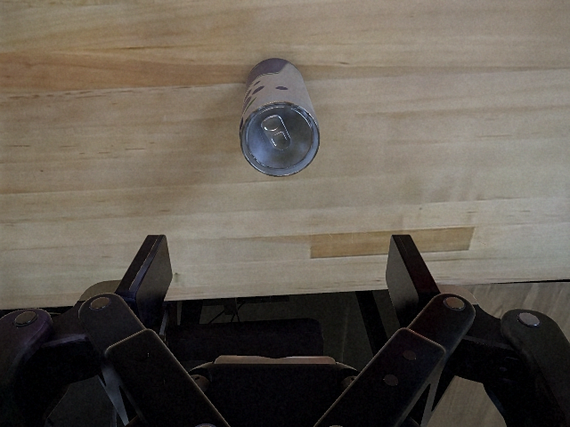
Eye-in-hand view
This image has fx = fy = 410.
How far is the can @ <276, 129> from where the picture was taken? Tell me briefly. Answer: About 0.26 meters.
How much further from the lens than the spot at pixel <227, 411> is the spot at pixel <569, 40>? Tell me briefly. Answer: Looks like 0.28 meters.
How far into the scene is the spot at pixel <360, 417>, counting from the camera? Tell me briefly. Answer: 0.08 meters or so.
